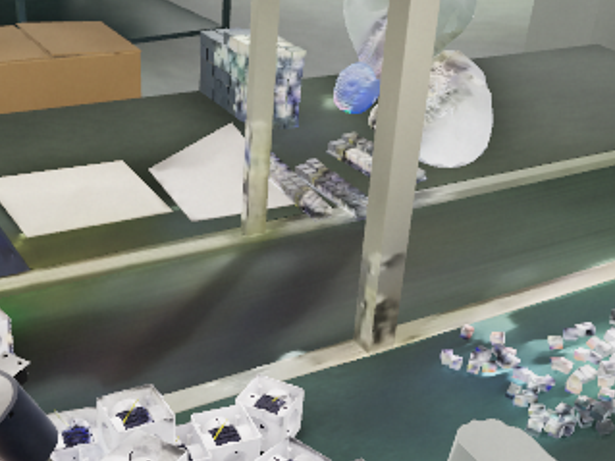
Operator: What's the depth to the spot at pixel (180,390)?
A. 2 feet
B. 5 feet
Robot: B.
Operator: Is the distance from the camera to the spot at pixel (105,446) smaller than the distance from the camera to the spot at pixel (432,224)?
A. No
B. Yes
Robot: B.
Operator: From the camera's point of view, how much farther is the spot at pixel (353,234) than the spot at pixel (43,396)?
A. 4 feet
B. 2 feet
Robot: B.
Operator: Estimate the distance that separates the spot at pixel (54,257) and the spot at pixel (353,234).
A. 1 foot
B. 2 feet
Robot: B.
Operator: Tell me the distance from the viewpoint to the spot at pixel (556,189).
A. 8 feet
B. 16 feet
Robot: A.
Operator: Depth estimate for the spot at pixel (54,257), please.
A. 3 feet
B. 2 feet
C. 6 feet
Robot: C.
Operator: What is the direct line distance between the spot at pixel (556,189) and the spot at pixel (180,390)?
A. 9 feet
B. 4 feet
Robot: B.
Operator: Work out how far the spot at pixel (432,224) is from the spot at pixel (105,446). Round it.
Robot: 4 feet
